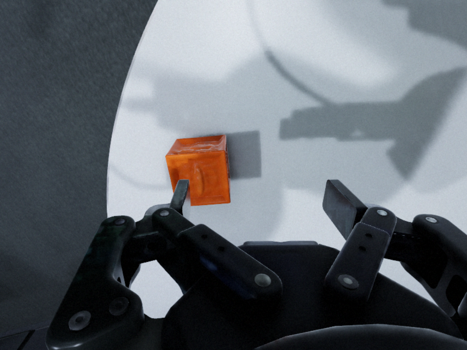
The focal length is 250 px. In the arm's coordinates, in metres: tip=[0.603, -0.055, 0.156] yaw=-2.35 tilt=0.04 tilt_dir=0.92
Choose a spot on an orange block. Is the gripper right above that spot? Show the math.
Orange block: pixel (203, 155)
Going straight down, the gripper lands at: (244, 138)
Error right in the picture ≈ -0.040 m
Error up in the picture ≈ -0.001 m
Picture right, in the arm's axes = (cos(yaw), sin(yaw)) = (cos(-2.35), sin(-2.35)) = (-0.703, -0.711)
Picture up, in the arm's axes = (-sin(yaw), cos(yaw)) = (0.711, -0.703)
Move = error right × picture right + error up × picture up = -0.040 × (-0.703, -0.711) + (-0.001) × (0.711, -0.703) = (0.027, 0.029) m
New position = tip + move = (0.603, -0.055) + (0.027, 0.029) = (0.630, -0.026) m
Length of the move = √(0.027² + 0.029²) = 0.040 m
Lined up (within 0.02 m)? 0.040 ≥ 0.02, so no
